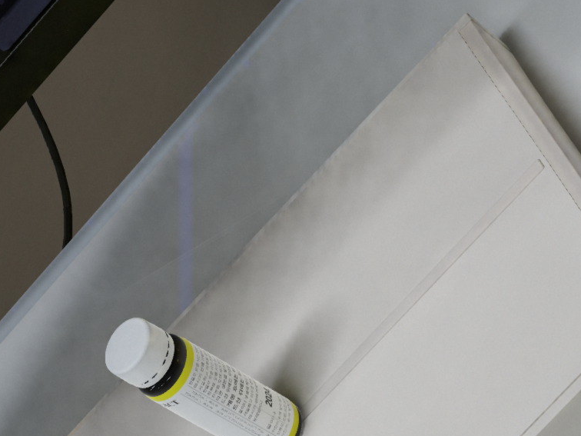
What's the z-distance of point 308,231 from the camera in m? No need to be exact. Format: JSON
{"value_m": 1.2}
Find the distance between point 456,28 and the camera. (in m) No need to be exact. Format: JSON
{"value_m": 1.2}
camera to point 444,337 distance pls
(in m) No need to be exact. Format: JSON
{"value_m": 1.2}
